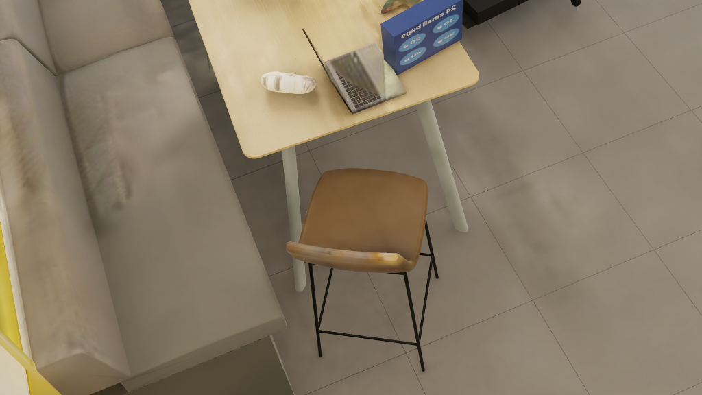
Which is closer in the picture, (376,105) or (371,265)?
(371,265)

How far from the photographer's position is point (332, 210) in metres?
3.10

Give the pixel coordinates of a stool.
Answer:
(382, 215)

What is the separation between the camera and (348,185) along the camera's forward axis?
3160 millimetres

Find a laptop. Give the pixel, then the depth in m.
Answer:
(357, 70), 3.106 m

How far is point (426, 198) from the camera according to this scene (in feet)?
10.11

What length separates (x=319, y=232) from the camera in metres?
3.05

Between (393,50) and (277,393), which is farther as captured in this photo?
(277,393)

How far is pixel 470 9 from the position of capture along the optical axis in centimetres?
440.0

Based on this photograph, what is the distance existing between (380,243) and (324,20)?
0.94m

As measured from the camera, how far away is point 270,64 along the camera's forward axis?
3.19 metres

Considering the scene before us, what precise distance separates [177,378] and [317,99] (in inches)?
43.77

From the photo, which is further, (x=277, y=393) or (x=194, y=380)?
(x=277, y=393)

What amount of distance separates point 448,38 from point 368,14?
1.212ft

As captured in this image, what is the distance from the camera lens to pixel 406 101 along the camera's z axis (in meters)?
3.02

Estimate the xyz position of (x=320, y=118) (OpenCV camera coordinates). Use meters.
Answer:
(-0.110, -0.286, 3.013)

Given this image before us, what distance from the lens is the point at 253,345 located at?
2.94 metres

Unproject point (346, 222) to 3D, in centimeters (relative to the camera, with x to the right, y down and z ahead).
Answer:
(-1.6, 9.2, 307.1)

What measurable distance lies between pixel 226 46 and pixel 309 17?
350mm
